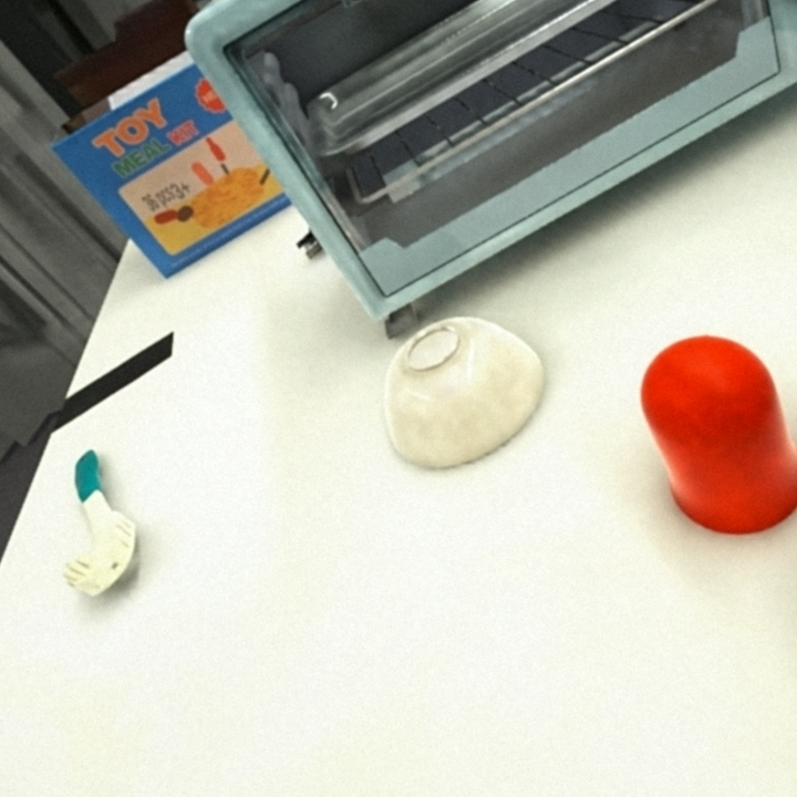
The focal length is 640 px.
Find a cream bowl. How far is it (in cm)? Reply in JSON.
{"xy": [442, 423], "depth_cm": 28.2}
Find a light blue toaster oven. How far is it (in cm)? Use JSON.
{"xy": [407, 158], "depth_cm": 32.1}
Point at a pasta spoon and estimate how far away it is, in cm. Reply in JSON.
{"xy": [110, 525], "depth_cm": 36.5}
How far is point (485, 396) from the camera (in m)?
0.281
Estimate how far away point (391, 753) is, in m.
0.207
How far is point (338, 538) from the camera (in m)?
0.288
